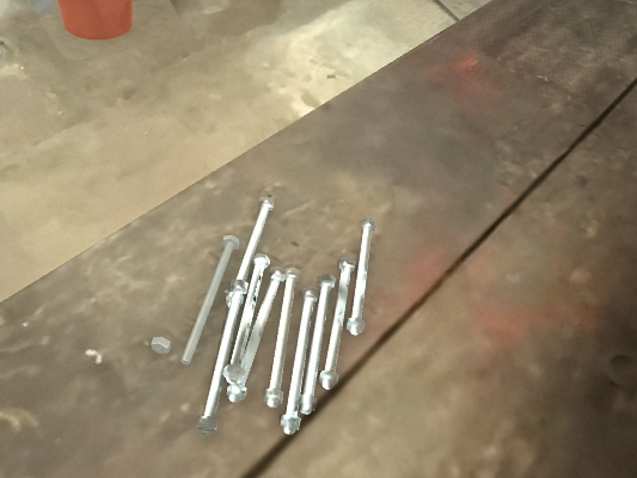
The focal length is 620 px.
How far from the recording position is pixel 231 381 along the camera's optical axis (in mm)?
293

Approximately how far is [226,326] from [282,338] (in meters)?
0.029

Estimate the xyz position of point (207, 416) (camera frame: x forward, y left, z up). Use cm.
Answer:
(28.1, 5.0, -8.1)

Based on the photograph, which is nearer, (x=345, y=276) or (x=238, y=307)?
(x=238, y=307)

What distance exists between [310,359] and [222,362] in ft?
0.144

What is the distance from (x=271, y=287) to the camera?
13.32 inches

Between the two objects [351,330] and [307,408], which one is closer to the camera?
[307,408]

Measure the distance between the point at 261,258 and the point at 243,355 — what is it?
6.4cm

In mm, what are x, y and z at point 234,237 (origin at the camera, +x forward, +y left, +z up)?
(355, 48, 1)

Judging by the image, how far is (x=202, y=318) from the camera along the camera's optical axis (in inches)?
12.56

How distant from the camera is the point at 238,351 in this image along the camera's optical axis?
30.2cm

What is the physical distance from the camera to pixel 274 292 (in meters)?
0.337

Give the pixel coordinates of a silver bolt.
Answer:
[317,339]

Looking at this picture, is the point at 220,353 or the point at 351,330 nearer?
the point at 220,353

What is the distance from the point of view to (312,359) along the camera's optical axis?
31.2 cm

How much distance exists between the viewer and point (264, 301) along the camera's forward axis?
332 millimetres

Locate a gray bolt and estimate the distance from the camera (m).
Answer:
(230, 244), 0.353 m

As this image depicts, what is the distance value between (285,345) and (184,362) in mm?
51

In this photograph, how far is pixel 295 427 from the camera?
11.36 inches
